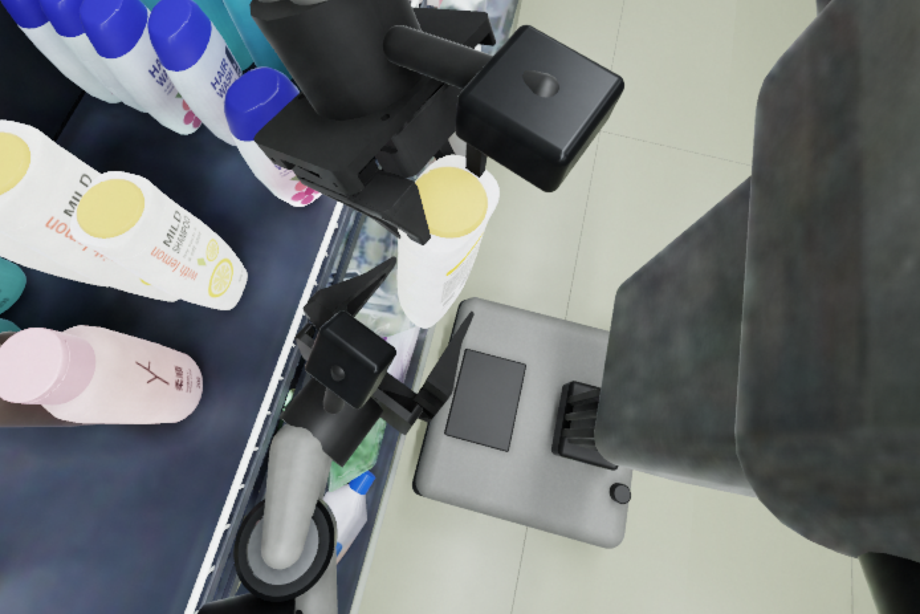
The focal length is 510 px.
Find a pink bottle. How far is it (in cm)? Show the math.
Location: (131, 370)
Opposite edges: (116, 422), (139, 338)
Span in the image = sqrt((139 - 116)^2 + (422 - 338)^2) = 87 px
True span: about 5.9 cm
Distance = focal length * true span / span in the image = 510 * 5.9 / 87 = 34.6 cm
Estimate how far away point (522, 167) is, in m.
0.167
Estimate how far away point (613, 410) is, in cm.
40.6
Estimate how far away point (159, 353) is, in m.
0.389
